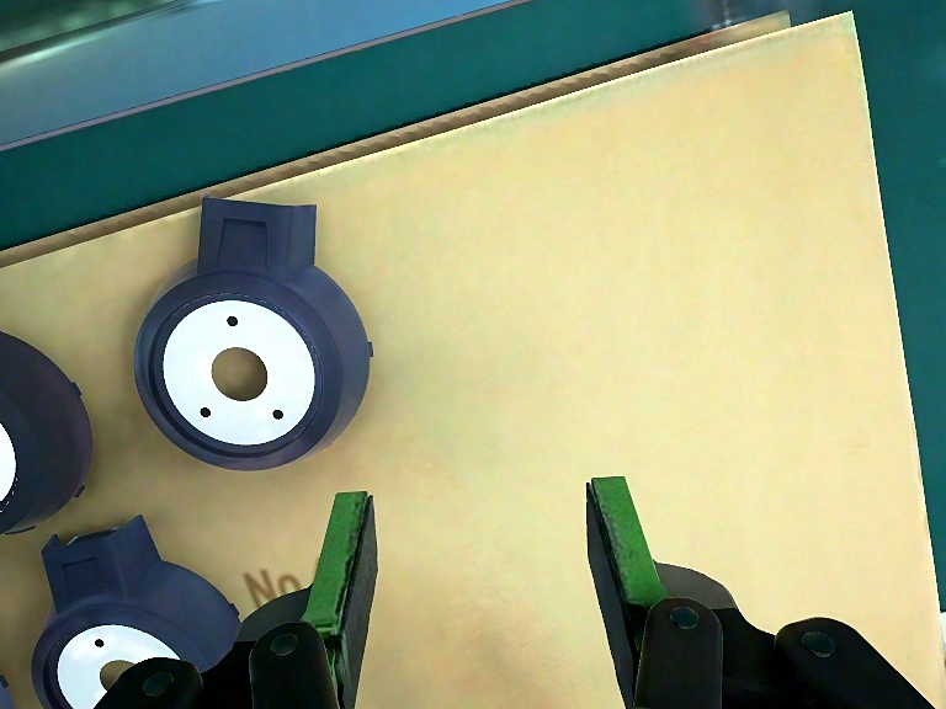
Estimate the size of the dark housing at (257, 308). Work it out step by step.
Physical size: about 10.6 cm
Edge pixels: (241, 471), (268, 203)
Apparent size = sqrt((268 - 241)^2 + (471 - 203)^2) = 269 px
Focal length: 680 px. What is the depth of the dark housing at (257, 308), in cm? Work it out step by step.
Distance = focal length * physical size / apparent size = 680 * 10.6 / 269 = 26.8 cm
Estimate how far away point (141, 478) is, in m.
0.31
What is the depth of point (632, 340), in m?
0.29
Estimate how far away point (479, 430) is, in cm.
29.9
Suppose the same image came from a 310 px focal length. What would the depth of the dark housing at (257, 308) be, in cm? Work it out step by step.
Distance = focal length * physical size / apparent size = 310 * 10.6 / 269 = 12.2 cm
